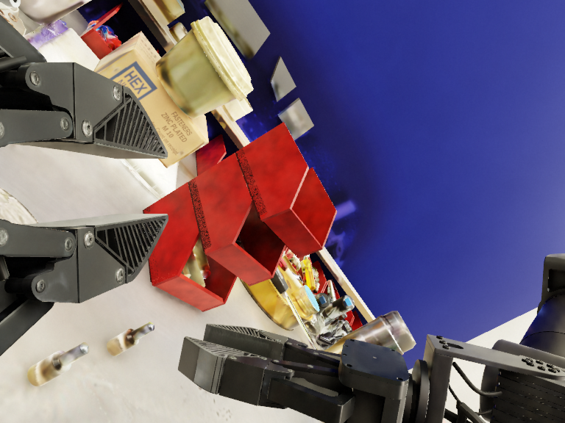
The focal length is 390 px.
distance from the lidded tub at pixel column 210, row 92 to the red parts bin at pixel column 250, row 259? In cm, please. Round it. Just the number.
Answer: 26
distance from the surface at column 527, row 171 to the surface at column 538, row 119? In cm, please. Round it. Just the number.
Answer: 17
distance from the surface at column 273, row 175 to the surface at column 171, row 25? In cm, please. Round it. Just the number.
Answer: 48
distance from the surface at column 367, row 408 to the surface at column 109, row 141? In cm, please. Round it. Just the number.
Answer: 24
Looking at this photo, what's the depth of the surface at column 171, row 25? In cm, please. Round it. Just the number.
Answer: 75
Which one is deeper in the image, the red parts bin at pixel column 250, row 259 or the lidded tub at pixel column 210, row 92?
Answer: lidded tub
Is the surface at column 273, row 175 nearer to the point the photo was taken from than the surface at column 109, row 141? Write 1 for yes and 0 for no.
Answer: 0
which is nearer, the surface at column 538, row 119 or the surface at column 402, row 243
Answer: surface at column 538, row 119
